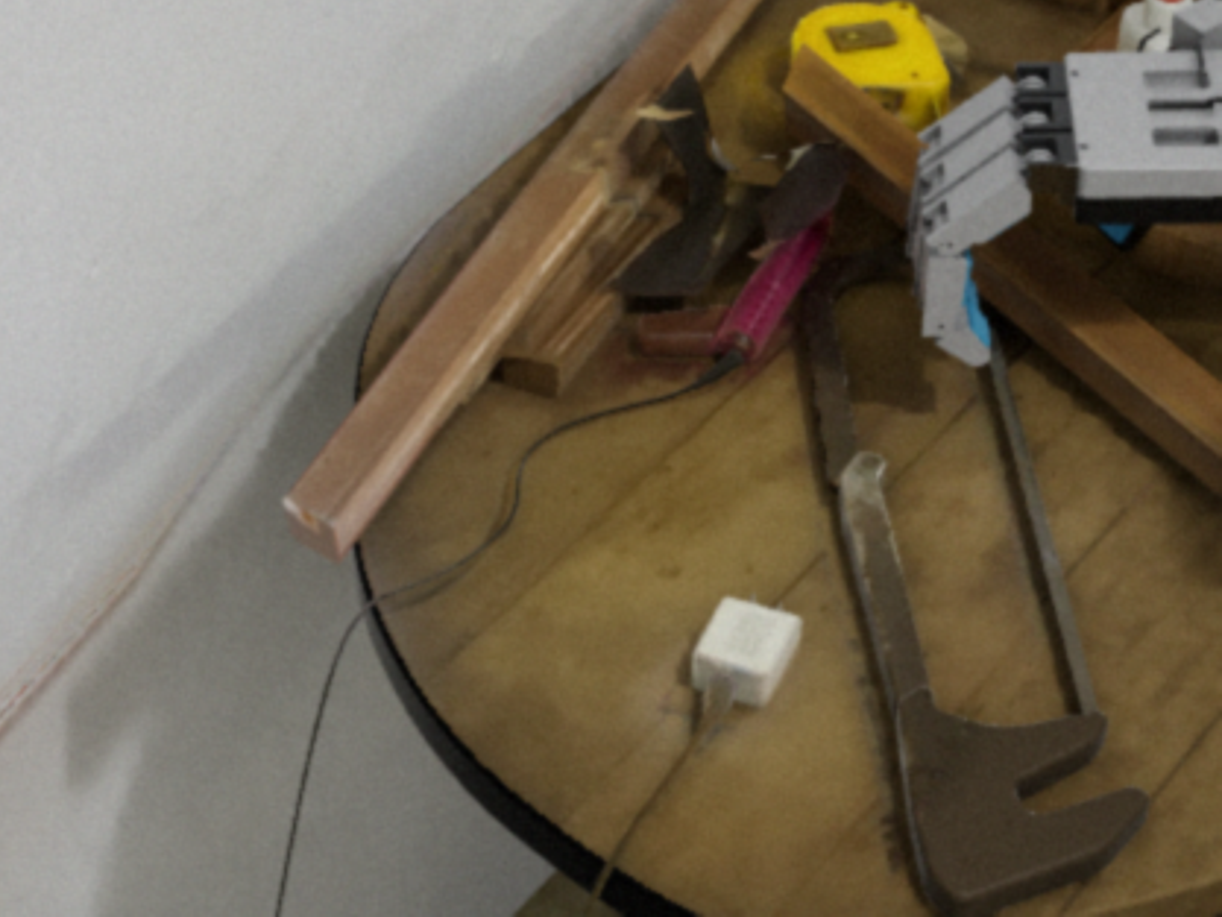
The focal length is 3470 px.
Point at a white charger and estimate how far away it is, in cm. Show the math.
Pixel: (737, 634)
Edge pixels: (706, 629), (787, 669)
Apparent size = √((787 - 706)² + (669 - 629)²) = 90 px
Physical size ≈ 4.6 cm
Distance from the camera = focal length × physical size / apparent size = 3470 × 4.6 / 90 = 177.4 cm
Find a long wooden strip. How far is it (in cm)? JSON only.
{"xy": [361, 452], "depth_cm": 180.3}
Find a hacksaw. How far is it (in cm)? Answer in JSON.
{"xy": [1027, 859], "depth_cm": 164.2}
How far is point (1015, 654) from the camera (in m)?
1.782
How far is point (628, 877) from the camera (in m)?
1.662
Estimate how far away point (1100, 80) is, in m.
1.829
